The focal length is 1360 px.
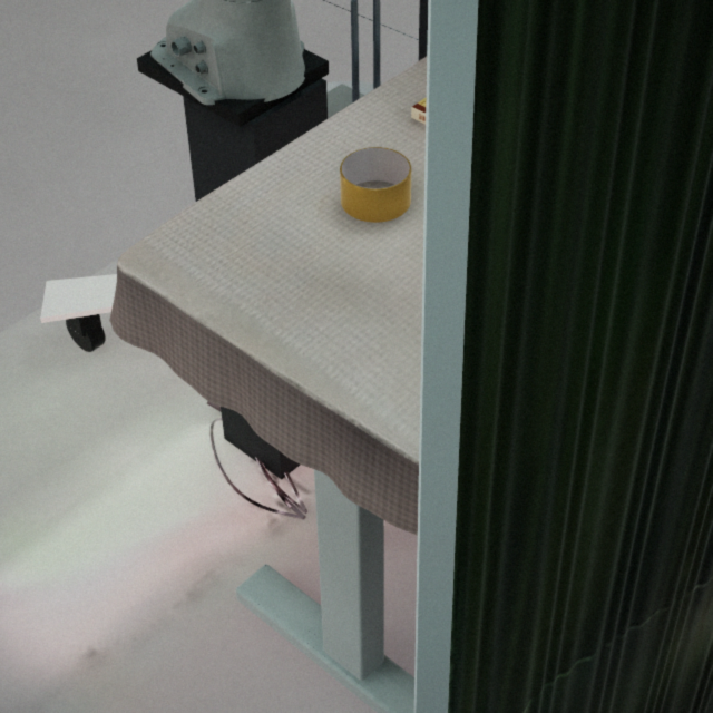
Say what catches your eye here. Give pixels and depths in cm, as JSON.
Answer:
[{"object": "yellow tape roll", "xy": [352, 169], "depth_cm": 167.4}]

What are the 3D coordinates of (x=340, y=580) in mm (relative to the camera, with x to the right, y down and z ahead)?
(-22, 304, 1848)

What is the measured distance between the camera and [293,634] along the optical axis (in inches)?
80.37

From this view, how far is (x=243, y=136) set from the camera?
5.986 feet

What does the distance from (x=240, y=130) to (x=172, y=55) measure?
15.7cm

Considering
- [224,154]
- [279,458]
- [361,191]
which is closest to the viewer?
[361,191]

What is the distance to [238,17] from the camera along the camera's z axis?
1.732 m

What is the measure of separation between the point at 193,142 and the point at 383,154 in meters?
0.366

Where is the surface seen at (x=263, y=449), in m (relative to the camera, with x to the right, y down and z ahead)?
(-0.156, 0.156, 2.281)

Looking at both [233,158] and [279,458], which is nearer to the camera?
[233,158]

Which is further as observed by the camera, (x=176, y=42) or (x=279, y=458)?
(x=279, y=458)

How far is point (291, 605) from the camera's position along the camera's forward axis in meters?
2.078

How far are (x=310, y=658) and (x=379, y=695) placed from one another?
5.22 inches

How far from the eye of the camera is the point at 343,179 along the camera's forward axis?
1625 mm

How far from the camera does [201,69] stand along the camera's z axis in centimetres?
180.0

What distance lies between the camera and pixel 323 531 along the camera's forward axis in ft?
5.920

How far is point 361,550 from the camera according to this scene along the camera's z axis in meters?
1.766

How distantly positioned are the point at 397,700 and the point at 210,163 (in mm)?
811
